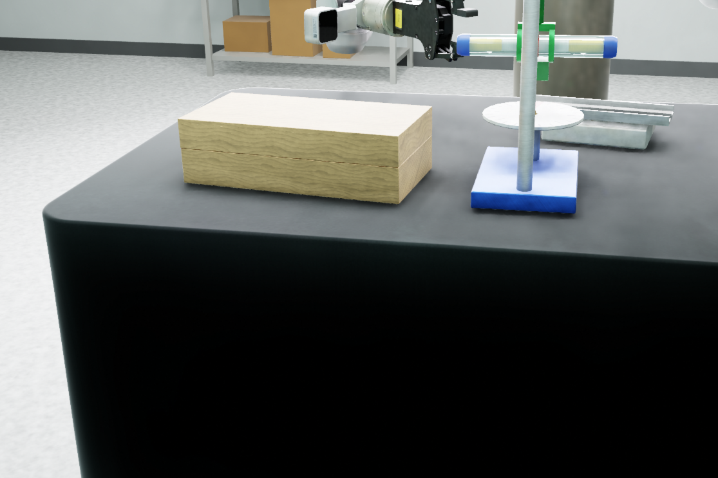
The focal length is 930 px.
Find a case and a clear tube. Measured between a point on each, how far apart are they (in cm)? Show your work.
Case: at (368, 156), depth ≈ 97.7 cm
Clear tube: at (576, 45), depth ≈ 100.0 cm
Gap in the image plane ≈ 25.2 cm
Depth gap = 100.0 - 97.7 = 2.3 cm
Straight-line distance = sqrt(gap in the image plane^2 + depth gap^2) = sqrt(25.2^2 + 2.3^2) = 25.3 cm
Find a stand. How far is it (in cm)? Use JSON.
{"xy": [530, 167], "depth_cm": 95.3}
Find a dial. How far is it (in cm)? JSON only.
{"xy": [550, 115], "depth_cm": 103.7}
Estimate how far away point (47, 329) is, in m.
2.31
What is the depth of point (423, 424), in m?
0.96
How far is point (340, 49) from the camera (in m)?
1.34
